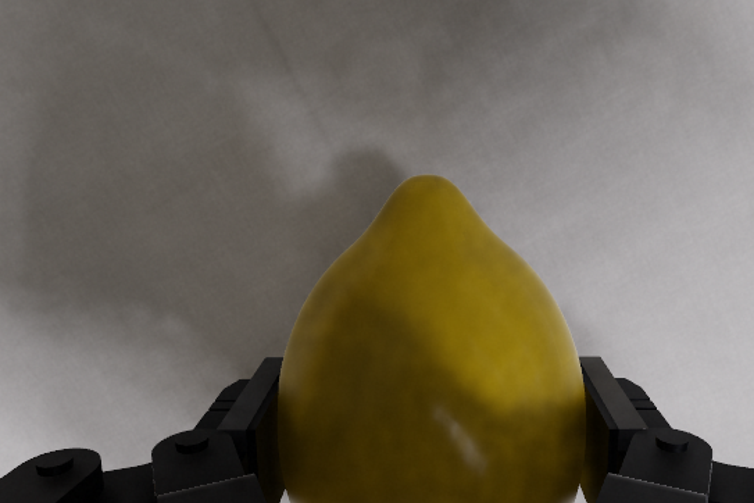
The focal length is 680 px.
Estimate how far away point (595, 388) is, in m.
0.129
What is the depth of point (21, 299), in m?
0.195
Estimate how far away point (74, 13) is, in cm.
18.0
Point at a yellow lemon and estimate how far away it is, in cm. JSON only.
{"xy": [449, 367], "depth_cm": 11.0}
